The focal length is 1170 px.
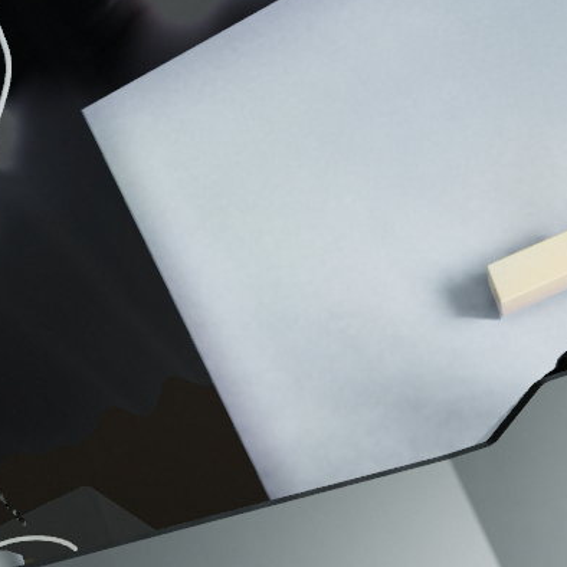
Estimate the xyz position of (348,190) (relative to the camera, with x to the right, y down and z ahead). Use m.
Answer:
(0.037, -0.053, 0.672)

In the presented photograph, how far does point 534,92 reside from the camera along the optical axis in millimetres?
672

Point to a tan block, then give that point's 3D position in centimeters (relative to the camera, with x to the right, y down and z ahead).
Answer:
(554, 261), at (13.8, -1.1, 60.4)

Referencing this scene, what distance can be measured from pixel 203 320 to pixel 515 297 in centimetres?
17.3

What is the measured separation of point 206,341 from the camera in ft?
2.141

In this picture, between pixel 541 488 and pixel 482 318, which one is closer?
pixel 541 488

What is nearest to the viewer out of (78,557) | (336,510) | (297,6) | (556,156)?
(78,557)

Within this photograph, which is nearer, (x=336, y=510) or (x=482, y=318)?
(x=336, y=510)

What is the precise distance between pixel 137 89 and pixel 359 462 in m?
0.278

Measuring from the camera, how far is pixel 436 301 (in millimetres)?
635

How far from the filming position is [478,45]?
692 mm

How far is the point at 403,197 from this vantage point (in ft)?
2.174

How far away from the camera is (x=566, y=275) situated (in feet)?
1.976

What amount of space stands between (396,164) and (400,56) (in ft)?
0.238

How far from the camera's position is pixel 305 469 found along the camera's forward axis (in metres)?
0.613

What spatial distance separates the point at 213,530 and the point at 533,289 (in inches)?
14.72

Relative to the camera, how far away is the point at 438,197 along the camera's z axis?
0.658 m

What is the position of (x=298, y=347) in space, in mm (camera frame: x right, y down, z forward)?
(8, 35, 640)
